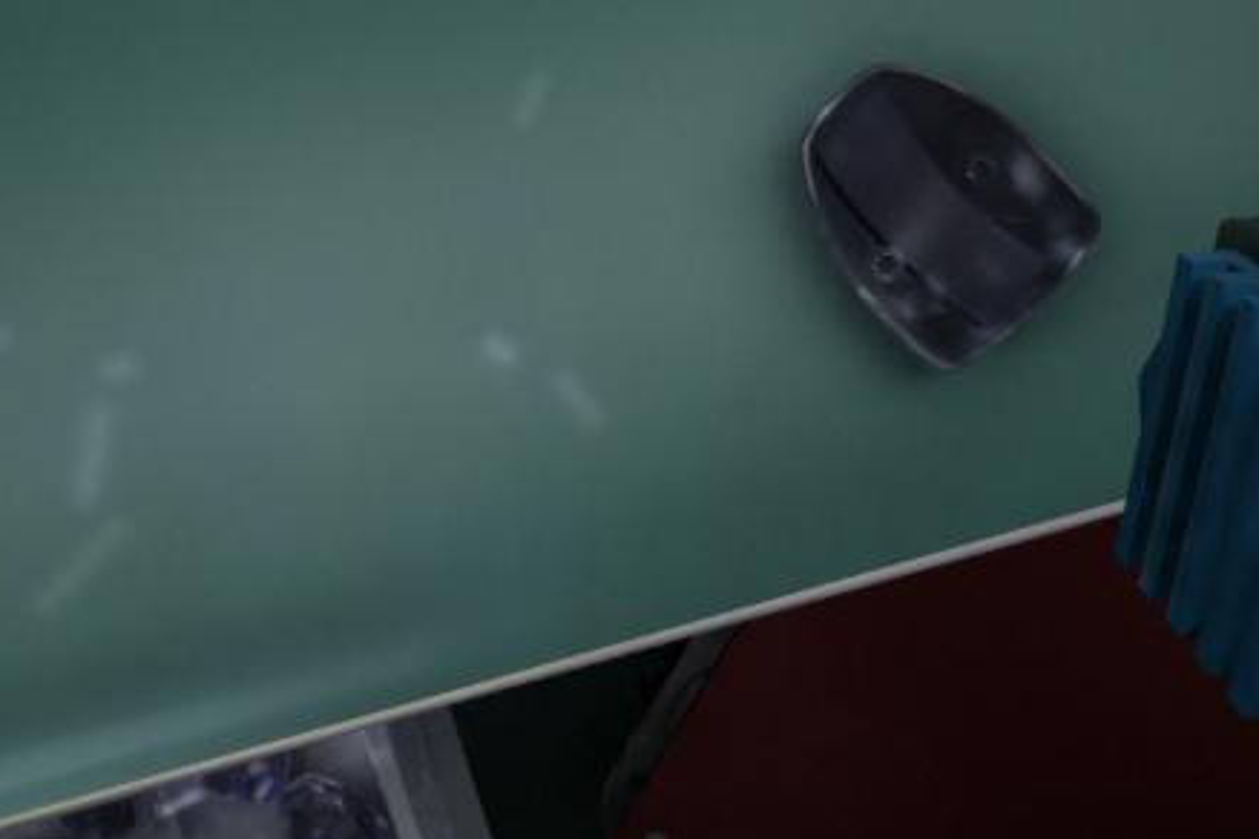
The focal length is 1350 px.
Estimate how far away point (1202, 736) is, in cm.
68.9
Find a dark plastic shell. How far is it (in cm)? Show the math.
Pixel: (967, 231)
Opposite edges: (828, 100), (1037, 310)
Size in pixels = √((1037 − 828)² + (310 − 100)²) = 296 px
Actual size ≈ 4.5 cm
Depth = focal length × actual size / size in pixels = 1350 × 4.5 / 296 = 20.5 cm
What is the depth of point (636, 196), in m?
0.219
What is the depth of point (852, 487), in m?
0.225
